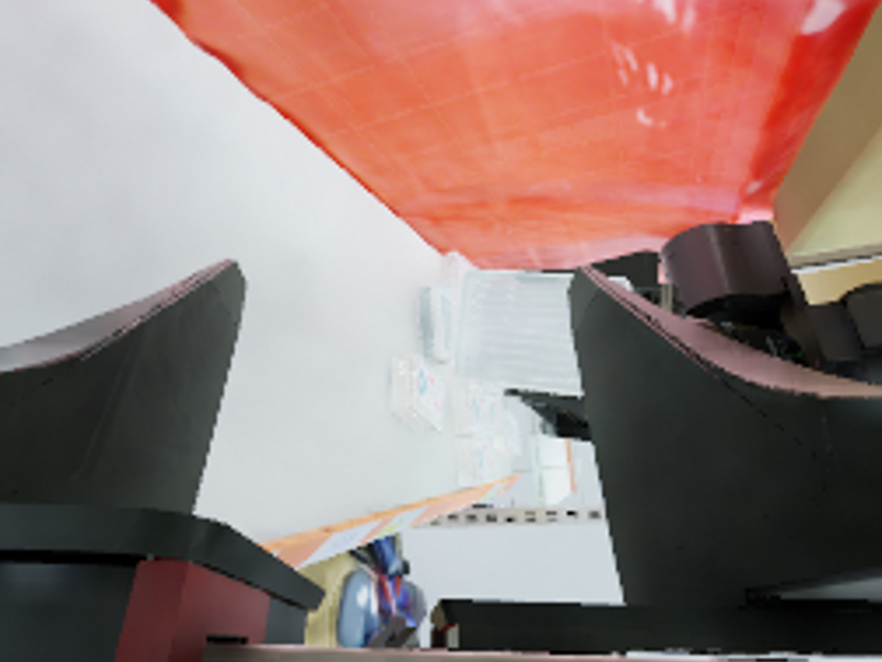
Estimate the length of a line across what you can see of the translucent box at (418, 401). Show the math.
Actual size: about 7.5 cm
Endpoints: (418, 354), (418, 430)
Size in the image = 430 - 354 = 76 px
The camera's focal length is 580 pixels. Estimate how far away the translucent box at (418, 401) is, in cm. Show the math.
Depth = focal length * actual size / size in the image = 580 * 7.5 / 76 = 57.2 cm
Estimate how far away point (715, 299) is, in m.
0.377
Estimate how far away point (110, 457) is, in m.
0.094
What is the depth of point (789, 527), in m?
0.067
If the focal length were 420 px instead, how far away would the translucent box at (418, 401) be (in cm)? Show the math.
Depth = focal length * actual size / size in the image = 420 * 7.5 / 76 = 41.4 cm
